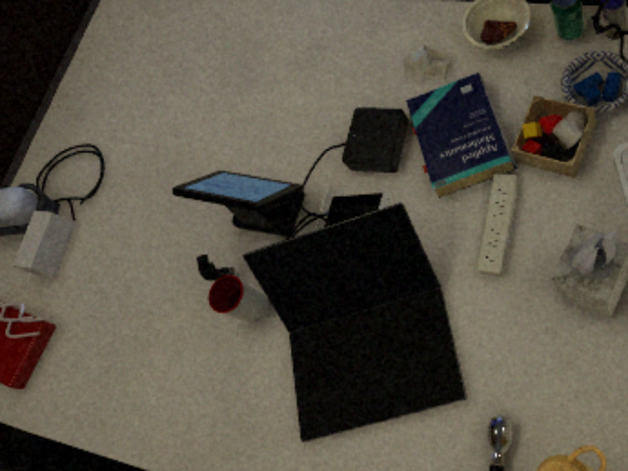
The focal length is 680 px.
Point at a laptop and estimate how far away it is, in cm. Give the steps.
Location: (390, 322)
Opposite edges: (327, 227), (389, 419)
Size in pixels = √((389 − 327)² + (419 − 227)²) = 202 px
True size ≈ 38.4 cm
Depth = focal length × true size ÷ size in pixels = 680 × 38.4 ÷ 202 = 129.3 cm
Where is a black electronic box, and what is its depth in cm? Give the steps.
Location: (381, 126)
Opposite edges: (368, 170), (382, 107)
Size in pixels = √((382 − 368)² + (170 − 107)²) = 65 px
True size ≈ 15.1 cm
Depth = focal length × true size ÷ size in pixels = 680 × 15.1 ÷ 65 = 158.0 cm
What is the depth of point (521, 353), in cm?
127.5
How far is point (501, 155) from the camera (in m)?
1.41
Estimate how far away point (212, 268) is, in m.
1.41
